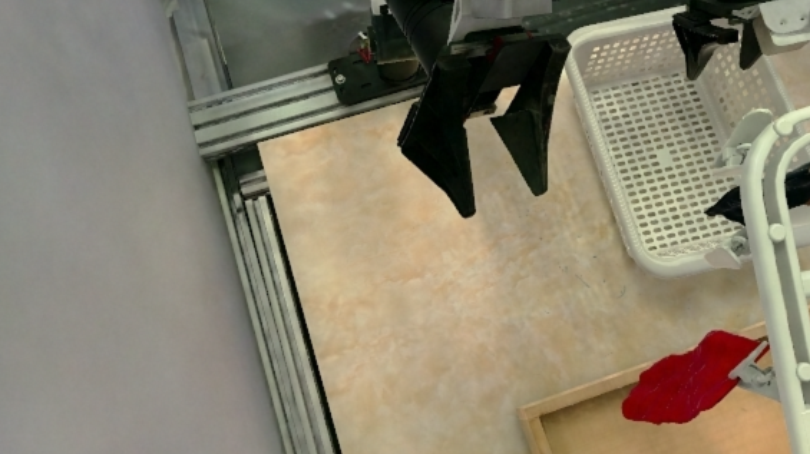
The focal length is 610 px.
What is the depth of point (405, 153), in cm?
48.9
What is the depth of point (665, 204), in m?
0.858
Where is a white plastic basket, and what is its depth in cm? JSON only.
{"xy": [668, 265], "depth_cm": 72.7}
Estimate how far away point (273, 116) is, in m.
0.897
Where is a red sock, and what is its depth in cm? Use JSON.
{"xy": [655, 391], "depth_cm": 51.7}
